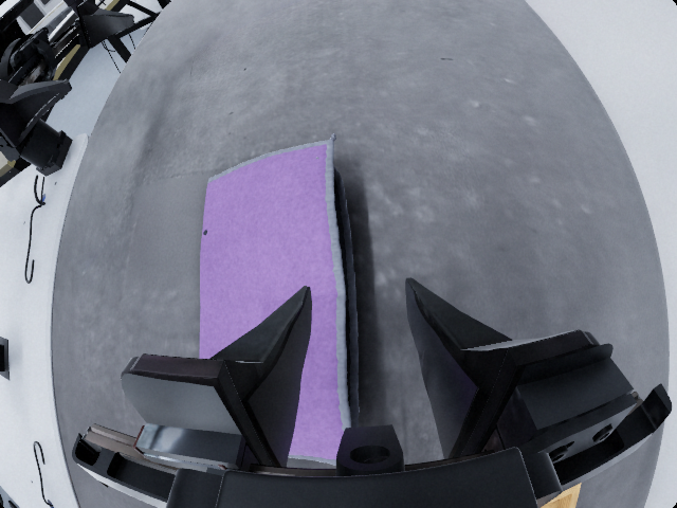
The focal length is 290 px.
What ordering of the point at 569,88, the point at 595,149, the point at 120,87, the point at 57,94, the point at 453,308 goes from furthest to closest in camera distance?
the point at 120,87
the point at 569,88
the point at 595,149
the point at 57,94
the point at 453,308

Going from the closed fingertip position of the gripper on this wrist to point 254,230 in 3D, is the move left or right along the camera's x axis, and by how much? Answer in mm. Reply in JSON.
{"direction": "left", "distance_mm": 67}

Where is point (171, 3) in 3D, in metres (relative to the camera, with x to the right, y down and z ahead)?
(-0.364, -0.547, 0.387)

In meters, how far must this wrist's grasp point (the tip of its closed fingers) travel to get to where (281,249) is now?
0.075

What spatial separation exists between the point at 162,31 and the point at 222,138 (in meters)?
0.371

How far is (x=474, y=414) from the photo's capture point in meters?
0.062

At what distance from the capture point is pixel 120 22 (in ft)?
0.543

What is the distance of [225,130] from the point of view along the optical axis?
10.01 inches

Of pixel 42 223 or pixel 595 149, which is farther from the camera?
pixel 42 223

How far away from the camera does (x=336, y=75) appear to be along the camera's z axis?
10.30 inches

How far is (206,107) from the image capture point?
10.52 inches

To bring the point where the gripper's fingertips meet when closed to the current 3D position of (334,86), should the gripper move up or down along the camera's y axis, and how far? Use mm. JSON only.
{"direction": "up", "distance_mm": 186}

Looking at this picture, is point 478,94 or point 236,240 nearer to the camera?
point 236,240

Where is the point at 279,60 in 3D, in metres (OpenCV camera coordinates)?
(-0.067, -0.222, 0.277)

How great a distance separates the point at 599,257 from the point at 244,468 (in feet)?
0.989

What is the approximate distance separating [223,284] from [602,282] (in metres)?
0.327

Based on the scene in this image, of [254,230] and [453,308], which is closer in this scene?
[453,308]

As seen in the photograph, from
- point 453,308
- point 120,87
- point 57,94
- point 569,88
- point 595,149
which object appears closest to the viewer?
point 453,308

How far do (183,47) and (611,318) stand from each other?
0.626 m

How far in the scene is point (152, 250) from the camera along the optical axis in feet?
0.748

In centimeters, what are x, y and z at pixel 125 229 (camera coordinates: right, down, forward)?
(-21.6, -2.5, 23.8)

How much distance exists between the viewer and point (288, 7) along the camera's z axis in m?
0.314

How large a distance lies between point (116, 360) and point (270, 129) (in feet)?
0.868

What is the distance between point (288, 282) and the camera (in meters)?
0.180

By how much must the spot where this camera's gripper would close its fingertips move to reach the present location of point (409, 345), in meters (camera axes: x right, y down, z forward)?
(0.042, 0.046, 0.066)

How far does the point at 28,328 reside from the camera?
0.217 m

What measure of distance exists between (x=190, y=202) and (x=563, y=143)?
0.376 metres
